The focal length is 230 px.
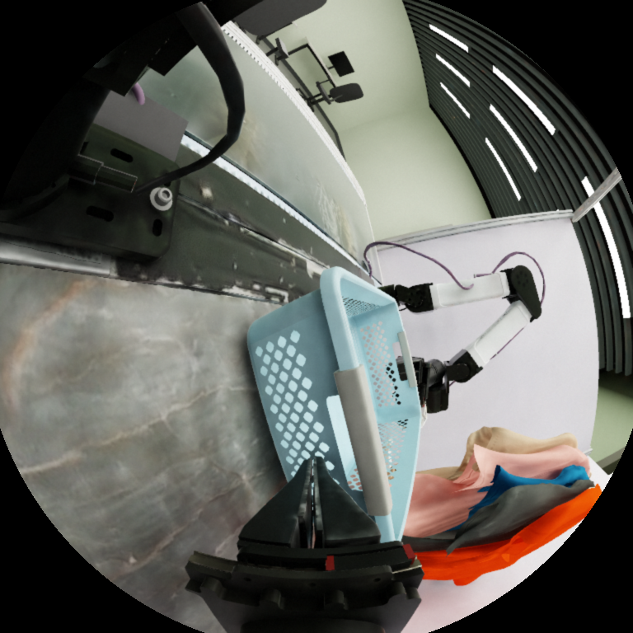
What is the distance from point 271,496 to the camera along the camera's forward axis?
0.510 ft

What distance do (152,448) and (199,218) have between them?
0.496 ft

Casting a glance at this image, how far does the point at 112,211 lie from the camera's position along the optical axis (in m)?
0.073

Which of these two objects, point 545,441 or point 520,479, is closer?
point 520,479

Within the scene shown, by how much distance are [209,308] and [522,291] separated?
1.893 feet

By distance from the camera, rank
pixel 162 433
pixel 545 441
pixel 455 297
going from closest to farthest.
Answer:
pixel 162 433 < pixel 545 441 < pixel 455 297

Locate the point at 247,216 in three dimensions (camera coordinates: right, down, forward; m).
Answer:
(-0.061, -0.089, 0.187)

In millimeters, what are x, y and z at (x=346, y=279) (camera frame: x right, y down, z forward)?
(19, -23, 145)

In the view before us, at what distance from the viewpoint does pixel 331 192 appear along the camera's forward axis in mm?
449

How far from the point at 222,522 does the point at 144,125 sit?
0.915ft

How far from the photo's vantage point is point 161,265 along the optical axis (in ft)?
0.367

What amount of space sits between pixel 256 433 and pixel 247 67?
0.504 m

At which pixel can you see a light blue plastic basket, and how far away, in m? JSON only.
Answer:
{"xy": [338, 415], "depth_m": 0.270}

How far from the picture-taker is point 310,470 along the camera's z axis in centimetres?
11.2

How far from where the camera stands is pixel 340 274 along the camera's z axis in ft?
0.427

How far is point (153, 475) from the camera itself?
82mm

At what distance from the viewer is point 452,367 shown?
1.445ft

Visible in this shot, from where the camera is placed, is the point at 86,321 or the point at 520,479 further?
the point at 520,479
